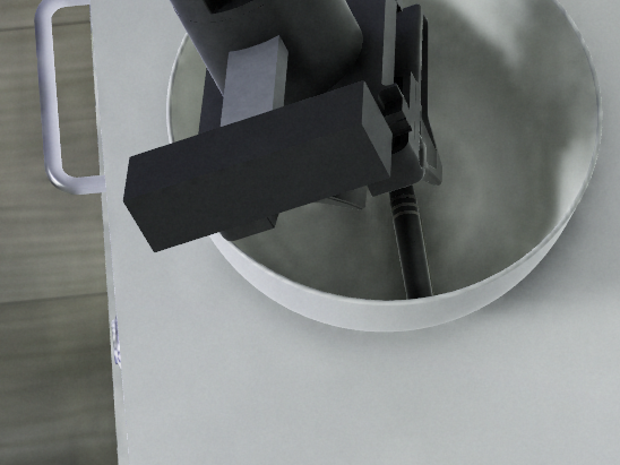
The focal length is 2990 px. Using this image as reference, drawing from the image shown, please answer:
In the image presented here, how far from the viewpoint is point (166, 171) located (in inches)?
40.85

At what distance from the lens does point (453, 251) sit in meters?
1.211

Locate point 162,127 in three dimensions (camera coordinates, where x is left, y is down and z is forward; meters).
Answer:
(0.061, -0.044, 1.245)

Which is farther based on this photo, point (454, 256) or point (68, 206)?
point (68, 206)

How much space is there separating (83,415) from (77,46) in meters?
0.304

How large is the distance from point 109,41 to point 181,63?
8.9 cm

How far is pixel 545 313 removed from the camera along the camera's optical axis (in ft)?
3.948

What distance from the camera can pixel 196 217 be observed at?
103.8cm

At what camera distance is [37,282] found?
7.120 feet

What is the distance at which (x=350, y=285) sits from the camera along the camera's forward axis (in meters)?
1.203

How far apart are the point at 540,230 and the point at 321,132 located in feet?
0.686

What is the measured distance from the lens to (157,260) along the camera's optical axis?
1.217 m

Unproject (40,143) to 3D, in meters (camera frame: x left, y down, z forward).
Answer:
(0.200, -0.066, 2.223)

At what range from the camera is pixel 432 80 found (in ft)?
4.086

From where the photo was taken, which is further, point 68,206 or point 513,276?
point 68,206

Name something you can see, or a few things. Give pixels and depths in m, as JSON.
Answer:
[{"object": "drawer handle", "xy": [43, 53], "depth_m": 1.406}]

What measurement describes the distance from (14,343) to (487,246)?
38.70 inches
